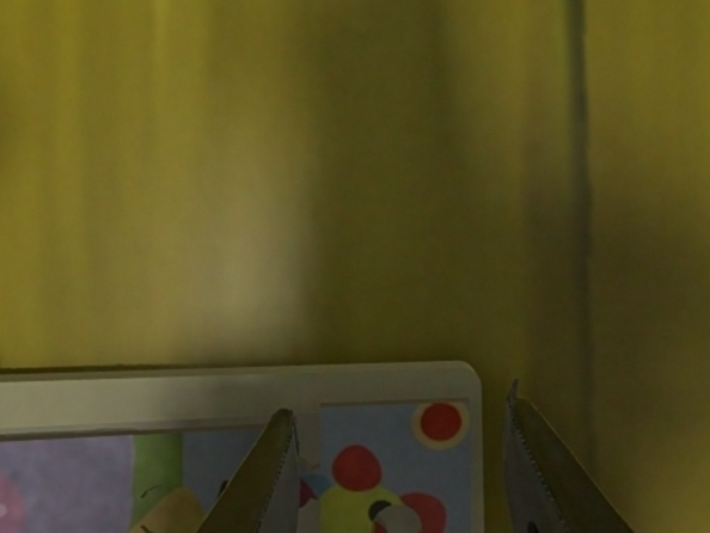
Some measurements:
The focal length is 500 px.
My hand camera: how far up or down to the surface at (378, 372) from my aim?

up 0.7 cm

Find the offset of the surface at (427, 390) from the fingertip point, expressed in the gripper frame.

right 0.5 cm / up 0.3 cm / forward 0.5 cm

Find the distance between the surface at (405, 380) and the camera.

roughly 10.1 cm

Give the depth of the surface at (378, 372) relative to the camera.

roughly 10.0 cm

